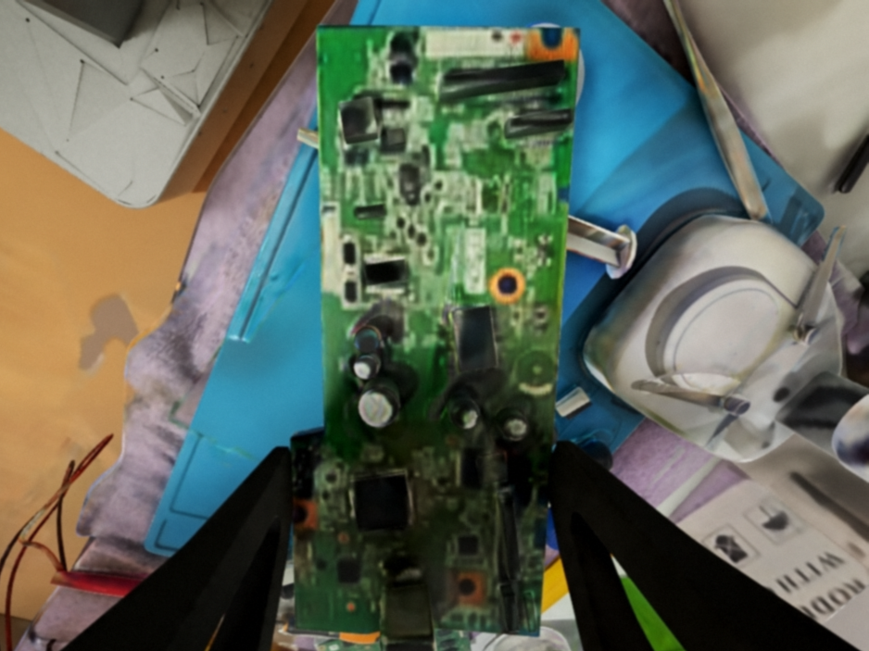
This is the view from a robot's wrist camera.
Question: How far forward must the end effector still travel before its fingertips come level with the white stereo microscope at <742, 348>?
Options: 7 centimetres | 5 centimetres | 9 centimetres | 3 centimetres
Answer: 9 centimetres

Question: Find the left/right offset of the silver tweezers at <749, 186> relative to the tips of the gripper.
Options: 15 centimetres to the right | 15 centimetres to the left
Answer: 15 centimetres to the right

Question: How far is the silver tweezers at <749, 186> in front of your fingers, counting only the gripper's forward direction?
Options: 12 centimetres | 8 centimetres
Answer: 12 centimetres

